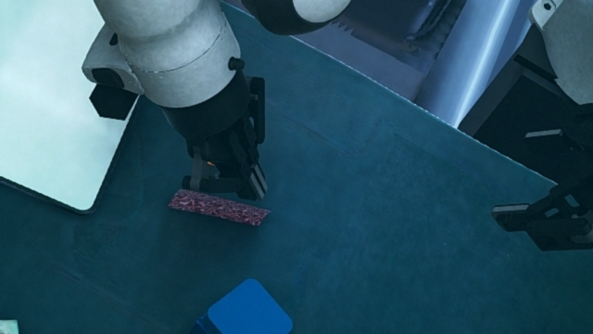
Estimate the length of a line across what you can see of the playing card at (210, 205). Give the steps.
Physical size: about 8.8 cm
Opposite edges: (172, 197), (264, 217)
Size in pixels = sqrt((264 - 172)^2 + (217 - 197)^2) = 94 px
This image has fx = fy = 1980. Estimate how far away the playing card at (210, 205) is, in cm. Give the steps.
Depth = focal length * physical size / size in pixels = 1980 * 8.8 / 94 = 185.4 cm
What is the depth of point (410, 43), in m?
2.16
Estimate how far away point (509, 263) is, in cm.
191.0
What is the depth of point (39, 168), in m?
1.81
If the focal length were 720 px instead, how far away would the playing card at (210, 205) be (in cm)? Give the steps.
Depth = focal length * physical size / size in pixels = 720 * 8.8 / 94 = 67.4 cm
